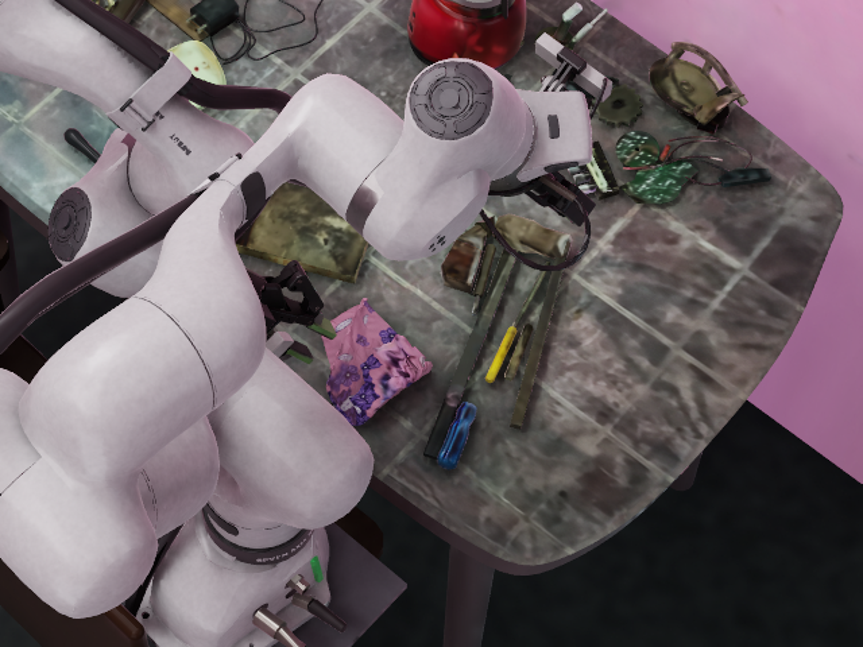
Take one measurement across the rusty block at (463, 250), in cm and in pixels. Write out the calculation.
Actual size: about 7.9 cm
Edges: (453, 288), (470, 227)
Apparent size = sqrt((470 - 453)^2 + (288 - 227)^2) = 63 px
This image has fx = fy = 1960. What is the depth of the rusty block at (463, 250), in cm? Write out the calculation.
Depth = focal length * actual size / apparent size = 1960 * 7.9 / 63 = 245.8 cm
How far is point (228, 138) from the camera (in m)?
1.83
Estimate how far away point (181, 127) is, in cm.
179.8
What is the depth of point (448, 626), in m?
2.54
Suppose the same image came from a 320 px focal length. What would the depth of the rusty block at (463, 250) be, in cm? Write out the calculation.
Depth = focal length * actual size / apparent size = 320 * 7.9 / 63 = 40.1 cm
